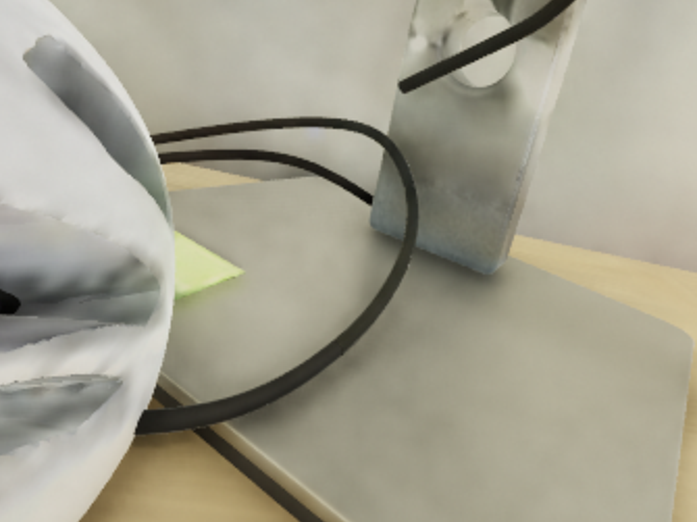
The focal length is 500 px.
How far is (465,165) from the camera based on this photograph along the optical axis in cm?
22.3

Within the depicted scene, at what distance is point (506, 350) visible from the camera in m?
0.18

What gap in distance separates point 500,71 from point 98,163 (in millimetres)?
279

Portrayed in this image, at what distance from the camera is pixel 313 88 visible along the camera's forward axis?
12.68 inches

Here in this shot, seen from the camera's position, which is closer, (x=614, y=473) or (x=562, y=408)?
(x=614, y=473)

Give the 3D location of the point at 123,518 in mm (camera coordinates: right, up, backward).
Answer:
(-43, -50, -114)

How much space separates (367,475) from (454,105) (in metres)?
0.16

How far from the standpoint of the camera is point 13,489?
8.1 centimetres

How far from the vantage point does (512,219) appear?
22.3 cm

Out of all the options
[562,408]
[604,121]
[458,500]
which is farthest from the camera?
[604,121]

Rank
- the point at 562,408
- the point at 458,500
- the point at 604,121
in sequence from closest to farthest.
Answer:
1. the point at 458,500
2. the point at 562,408
3. the point at 604,121

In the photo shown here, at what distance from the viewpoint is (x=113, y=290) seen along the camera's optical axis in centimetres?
11.1

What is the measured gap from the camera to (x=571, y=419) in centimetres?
14.7

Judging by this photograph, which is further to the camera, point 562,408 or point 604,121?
point 604,121

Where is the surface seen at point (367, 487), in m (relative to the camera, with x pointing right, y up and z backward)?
(0.006, -0.048, -0.115)

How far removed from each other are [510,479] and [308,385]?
2.23 inches

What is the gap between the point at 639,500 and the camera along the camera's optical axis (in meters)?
0.12

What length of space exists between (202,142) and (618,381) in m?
0.28

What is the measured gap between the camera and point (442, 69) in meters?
0.18

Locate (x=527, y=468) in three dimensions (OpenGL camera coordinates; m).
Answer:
(0.046, -0.051, -0.126)

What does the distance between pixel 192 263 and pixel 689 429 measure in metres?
0.19

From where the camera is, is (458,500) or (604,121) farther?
(604,121)

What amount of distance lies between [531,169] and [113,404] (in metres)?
0.18
